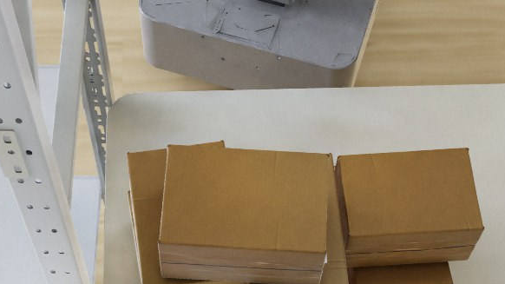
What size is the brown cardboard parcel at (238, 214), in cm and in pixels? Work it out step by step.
Actual span ≈ 18.9 cm
Endpoints: (162, 210), (326, 220)
Span in pixels = √((326 − 162)² + (220 − 210)²) = 164 px
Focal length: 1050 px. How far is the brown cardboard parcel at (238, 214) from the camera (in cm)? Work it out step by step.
Distance from the camera = focal length × actual span ÷ span in pixels = 1050 × 18.9 ÷ 164 = 121.0 cm
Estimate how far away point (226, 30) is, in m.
2.289
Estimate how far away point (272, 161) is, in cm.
124.5
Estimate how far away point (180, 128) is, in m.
1.614
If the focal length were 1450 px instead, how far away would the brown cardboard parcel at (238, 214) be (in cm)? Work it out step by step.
Distance from the camera = focal length × actual span ÷ span in pixels = 1450 × 18.9 ÷ 164 = 167.1 cm
